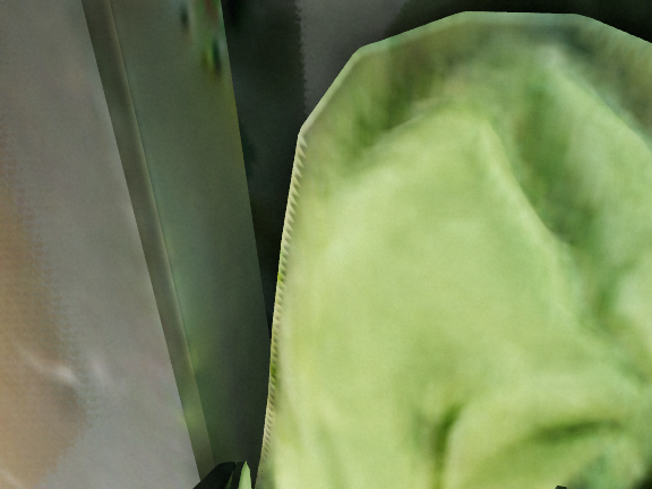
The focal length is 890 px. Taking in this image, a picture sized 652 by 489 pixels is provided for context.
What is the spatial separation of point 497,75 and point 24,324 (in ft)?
0.207

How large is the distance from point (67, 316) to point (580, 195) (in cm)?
5.7

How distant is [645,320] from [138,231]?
1.86 inches

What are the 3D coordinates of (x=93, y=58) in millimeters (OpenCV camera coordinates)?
(-19, -15, 73)

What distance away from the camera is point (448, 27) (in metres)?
0.069

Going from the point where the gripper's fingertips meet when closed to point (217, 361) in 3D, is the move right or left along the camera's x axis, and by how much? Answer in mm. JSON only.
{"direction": "left", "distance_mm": 20}

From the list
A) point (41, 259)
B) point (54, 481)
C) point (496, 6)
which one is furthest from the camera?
point (54, 481)

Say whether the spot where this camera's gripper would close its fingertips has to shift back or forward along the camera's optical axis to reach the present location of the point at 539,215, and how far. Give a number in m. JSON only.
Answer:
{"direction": "back", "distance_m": 0.020}

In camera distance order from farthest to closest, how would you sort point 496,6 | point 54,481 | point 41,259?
point 54,481
point 41,259
point 496,6

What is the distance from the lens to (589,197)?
0.074 m

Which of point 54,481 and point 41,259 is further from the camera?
point 54,481

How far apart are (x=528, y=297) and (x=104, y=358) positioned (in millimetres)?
48

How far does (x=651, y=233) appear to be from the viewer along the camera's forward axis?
0.073 m

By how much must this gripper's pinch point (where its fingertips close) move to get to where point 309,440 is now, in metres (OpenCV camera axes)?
(-0.009, -0.007, 0.011)

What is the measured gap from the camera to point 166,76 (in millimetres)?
80

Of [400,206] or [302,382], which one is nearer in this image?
[400,206]

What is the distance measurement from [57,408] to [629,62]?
0.265 ft

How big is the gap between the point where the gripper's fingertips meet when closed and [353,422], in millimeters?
12

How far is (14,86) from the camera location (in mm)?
79

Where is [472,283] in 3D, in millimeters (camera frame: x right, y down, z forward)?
(14, 4, 83)

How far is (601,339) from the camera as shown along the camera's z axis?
0.269ft

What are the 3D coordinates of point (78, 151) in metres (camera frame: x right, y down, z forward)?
(-0.022, -0.008, 0.081)

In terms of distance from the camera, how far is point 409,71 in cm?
7.2

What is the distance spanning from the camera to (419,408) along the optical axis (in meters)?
0.097

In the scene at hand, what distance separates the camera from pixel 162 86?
80 millimetres

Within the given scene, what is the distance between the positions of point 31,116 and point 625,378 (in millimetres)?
60

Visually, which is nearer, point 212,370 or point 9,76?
point 9,76
